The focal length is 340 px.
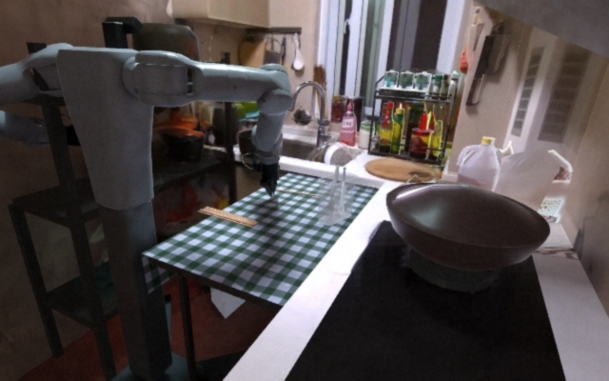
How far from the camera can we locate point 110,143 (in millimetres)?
874

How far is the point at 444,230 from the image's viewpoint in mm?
714

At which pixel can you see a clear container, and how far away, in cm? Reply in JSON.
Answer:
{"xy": [341, 194], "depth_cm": 120.2}

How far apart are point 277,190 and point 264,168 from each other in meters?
0.228

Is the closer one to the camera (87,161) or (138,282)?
(87,161)

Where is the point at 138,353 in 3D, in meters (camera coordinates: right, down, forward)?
(-0.569, 0.559, 1.174)

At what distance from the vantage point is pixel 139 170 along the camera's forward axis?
3.114 feet

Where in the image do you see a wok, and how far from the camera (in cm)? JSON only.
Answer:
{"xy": [481, 224], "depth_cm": 71.2}

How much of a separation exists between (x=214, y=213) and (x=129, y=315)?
0.425 metres

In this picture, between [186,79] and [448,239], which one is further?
[186,79]

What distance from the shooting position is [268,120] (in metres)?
1.057

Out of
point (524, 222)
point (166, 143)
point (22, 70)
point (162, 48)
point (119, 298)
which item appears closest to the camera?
point (524, 222)

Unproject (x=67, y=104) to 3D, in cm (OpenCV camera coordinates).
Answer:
(-61.8, -22.4, 89.2)

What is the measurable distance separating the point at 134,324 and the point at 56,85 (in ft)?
2.498

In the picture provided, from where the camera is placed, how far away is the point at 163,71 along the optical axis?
2.532 feet

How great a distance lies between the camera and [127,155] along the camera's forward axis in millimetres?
904

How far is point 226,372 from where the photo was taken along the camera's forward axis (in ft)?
4.429

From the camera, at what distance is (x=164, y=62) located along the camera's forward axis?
2.507 ft

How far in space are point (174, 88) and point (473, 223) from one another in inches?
28.59
